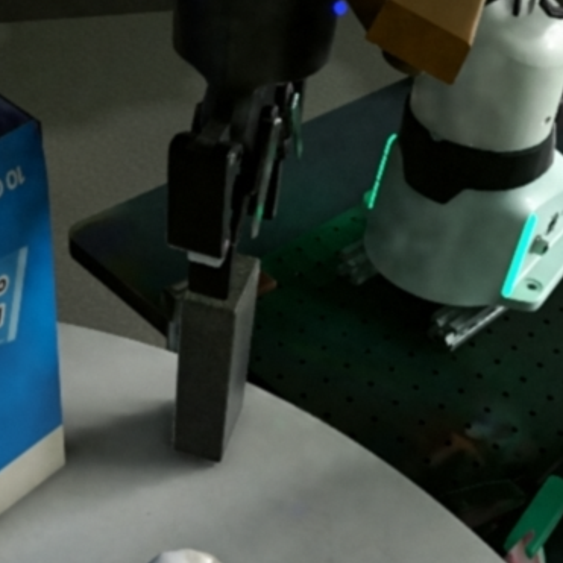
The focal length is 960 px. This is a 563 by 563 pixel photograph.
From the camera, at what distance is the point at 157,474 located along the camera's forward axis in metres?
0.583

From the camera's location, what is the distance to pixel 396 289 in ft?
2.812

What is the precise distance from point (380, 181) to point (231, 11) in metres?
0.450

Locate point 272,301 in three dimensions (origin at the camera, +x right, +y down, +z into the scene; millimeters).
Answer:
(-8, 17, 827)

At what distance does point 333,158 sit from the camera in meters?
1.032

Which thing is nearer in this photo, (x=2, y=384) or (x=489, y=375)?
(x=2, y=384)

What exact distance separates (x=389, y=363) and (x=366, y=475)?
19.6cm

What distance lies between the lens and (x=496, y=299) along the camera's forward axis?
0.787 metres

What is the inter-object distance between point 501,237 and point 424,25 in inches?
16.61

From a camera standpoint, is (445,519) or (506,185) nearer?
(445,519)

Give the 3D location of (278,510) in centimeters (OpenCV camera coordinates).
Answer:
(-0.2, 13.3, 57.3)

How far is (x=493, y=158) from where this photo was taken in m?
0.707

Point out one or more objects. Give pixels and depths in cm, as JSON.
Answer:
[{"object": "dark grey block", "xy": [210, 334], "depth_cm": 52.7}]

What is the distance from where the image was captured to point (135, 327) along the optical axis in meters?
2.199

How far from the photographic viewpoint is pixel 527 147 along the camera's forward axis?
715 millimetres

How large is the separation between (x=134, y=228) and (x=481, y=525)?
16.46 inches

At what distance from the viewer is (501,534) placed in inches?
27.05

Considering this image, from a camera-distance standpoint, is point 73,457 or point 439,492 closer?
point 73,457
